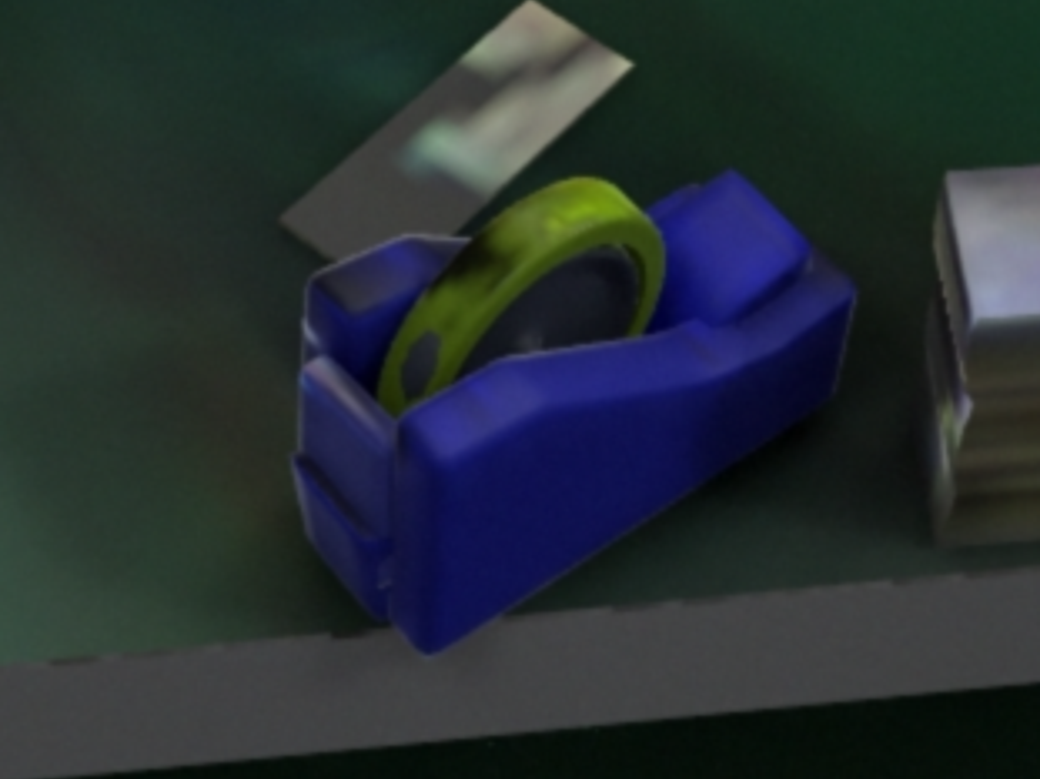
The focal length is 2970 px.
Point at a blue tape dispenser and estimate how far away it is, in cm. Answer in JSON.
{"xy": [593, 409], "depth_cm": 87.7}
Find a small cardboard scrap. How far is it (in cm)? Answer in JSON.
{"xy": [553, 71], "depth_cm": 108.2}
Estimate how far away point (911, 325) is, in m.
1.01
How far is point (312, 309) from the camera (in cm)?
88.5
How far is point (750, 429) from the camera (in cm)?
94.8
